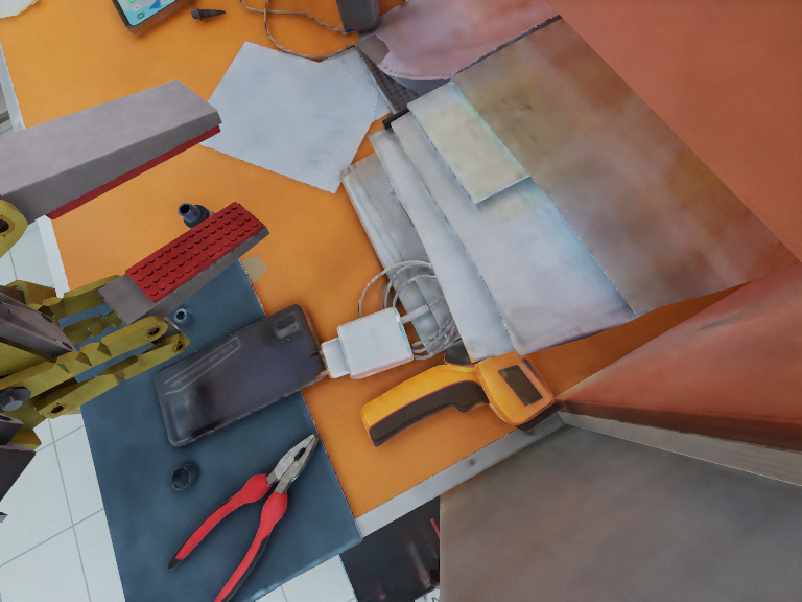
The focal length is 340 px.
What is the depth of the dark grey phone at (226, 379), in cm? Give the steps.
Physical span ≈ 16.2 cm
Opposite edges: (161, 411), (316, 337)
Apparent span = √((316 - 161)² + (411 - 337)²) = 172 px
Depth = focal length · physical span / apparent span = 340 · 16.2 / 172 = 32.0 cm
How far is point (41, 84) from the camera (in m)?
0.464
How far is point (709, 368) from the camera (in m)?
0.164
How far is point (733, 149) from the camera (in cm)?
7.5
